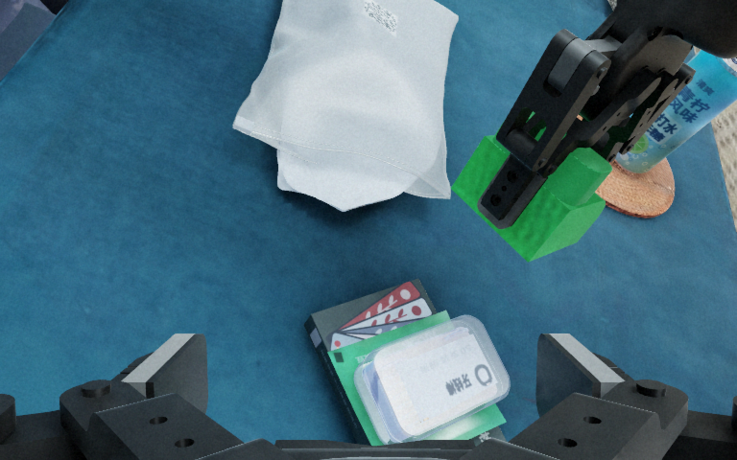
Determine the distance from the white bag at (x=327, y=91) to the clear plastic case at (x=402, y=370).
roughly 23.4 cm
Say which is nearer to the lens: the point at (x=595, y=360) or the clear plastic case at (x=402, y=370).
The point at (x=595, y=360) is the nearer one.
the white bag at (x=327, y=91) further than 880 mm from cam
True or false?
False.
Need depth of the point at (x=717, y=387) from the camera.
Depth: 53.1 cm.
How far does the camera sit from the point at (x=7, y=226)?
37.6 cm, roughly.
